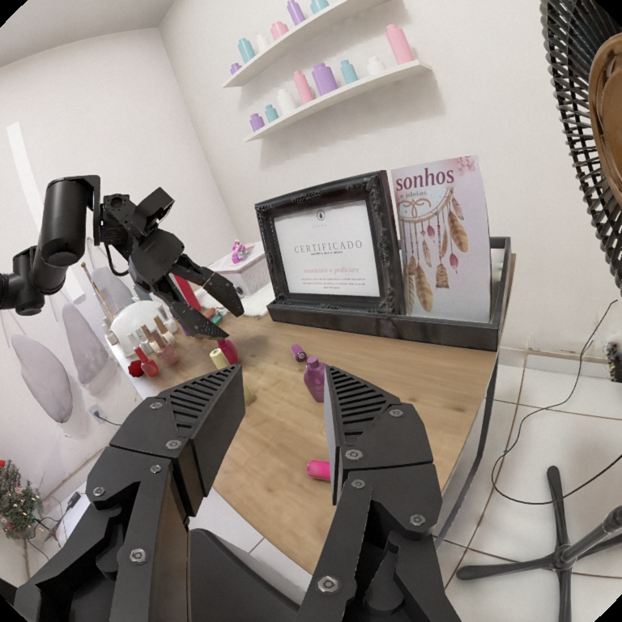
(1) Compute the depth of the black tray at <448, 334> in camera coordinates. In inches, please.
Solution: 12.9 inches
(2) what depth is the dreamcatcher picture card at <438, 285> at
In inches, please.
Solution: 13.7 inches
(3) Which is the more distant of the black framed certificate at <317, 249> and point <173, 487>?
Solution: the black framed certificate at <317, 249>
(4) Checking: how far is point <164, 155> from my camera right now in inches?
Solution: 57.1 inches
